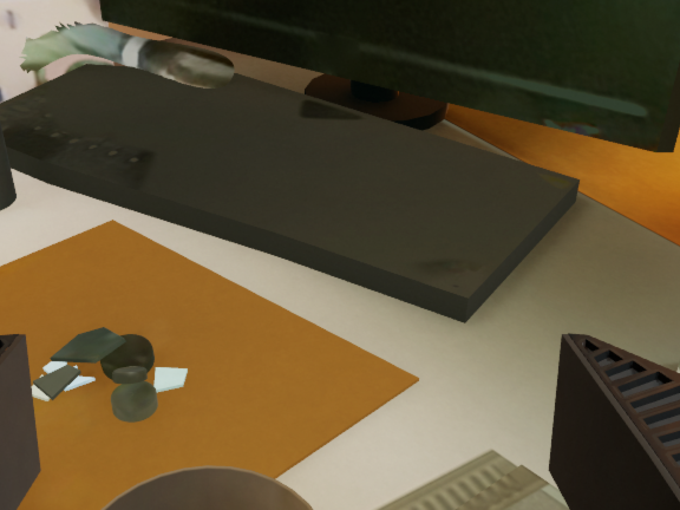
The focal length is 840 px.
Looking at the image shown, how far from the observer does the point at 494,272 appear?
0.464m

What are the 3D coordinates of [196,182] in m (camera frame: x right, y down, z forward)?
(-0.094, -0.047, 0.544)

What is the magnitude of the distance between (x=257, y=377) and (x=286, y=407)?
0.085 feet

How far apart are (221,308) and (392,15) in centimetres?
23.6

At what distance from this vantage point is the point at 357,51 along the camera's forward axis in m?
0.583

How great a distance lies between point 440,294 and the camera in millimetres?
450

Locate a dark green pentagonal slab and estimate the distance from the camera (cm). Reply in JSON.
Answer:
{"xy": [72, 351], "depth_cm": 41.0}

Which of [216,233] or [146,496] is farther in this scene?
[216,233]

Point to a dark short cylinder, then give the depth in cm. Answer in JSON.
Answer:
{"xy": [124, 407], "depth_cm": 37.7}

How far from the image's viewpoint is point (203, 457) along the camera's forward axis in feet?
1.192

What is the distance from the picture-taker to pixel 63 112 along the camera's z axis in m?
0.634

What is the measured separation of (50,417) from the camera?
1.253 feet

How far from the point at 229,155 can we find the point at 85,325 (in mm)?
184

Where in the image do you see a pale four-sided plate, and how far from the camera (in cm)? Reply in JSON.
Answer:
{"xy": [176, 377], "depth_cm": 40.4}

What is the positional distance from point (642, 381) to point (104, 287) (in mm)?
383

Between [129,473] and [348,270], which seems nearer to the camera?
[129,473]

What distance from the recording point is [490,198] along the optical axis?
1.746ft

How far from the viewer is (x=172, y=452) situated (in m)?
0.365

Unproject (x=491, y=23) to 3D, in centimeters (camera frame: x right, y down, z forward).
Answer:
(9.4, -14.4, 52.3)

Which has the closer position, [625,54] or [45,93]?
[625,54]
